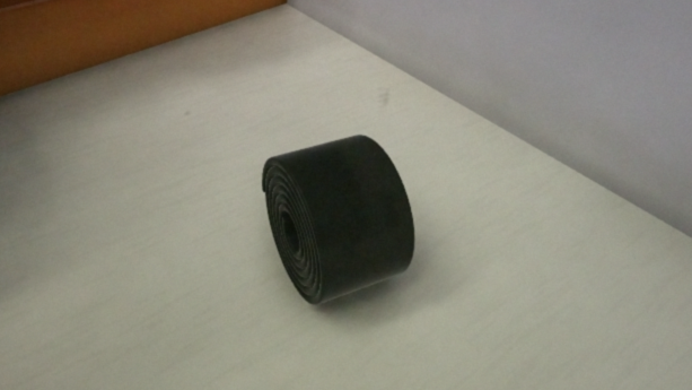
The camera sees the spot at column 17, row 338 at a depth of 25.4 cm.
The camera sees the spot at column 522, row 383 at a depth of 24.3 cm.
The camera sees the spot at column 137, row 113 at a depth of 38.7 cm.
